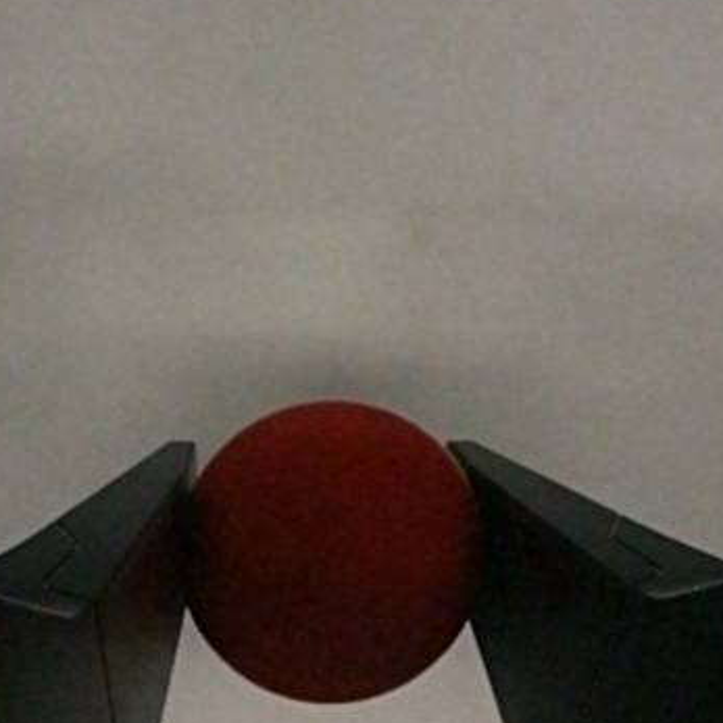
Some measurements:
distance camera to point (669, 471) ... 7.5in
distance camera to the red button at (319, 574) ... 3.4in
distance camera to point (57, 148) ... 7.5in
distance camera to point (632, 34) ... 9.0in
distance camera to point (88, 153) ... 7.5in
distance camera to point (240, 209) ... 7.6in
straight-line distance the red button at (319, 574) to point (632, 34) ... 8.7in
